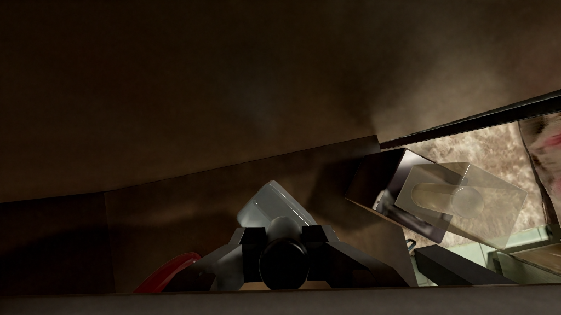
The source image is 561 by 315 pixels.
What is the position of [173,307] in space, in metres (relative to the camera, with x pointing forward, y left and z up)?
(0.034, 0.022, -0.031)

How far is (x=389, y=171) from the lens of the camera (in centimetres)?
12.6

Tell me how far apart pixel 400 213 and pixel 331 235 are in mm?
79

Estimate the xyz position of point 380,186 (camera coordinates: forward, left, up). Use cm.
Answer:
(12.7, -7.7, -2.2)

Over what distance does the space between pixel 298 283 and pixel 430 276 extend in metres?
1.341

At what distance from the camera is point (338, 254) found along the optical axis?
0.063 m

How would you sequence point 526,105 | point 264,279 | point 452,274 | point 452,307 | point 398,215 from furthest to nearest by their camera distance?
point 452,274 > point 526,105 > point 398,215 > point 264,279 > point 452,307

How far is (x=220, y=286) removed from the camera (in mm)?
60

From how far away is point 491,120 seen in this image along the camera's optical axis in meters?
0.234

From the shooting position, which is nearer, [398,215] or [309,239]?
[309,239]

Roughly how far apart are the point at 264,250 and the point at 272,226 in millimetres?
22

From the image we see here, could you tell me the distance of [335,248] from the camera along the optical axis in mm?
65

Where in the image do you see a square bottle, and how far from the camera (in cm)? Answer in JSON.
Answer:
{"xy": [375, 179], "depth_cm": 13.9}

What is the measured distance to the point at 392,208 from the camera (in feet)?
0.392

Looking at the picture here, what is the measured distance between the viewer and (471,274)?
0.742 m

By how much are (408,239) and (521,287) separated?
0.365m

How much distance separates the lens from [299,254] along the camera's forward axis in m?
0.064

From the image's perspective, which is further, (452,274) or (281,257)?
(452,274)
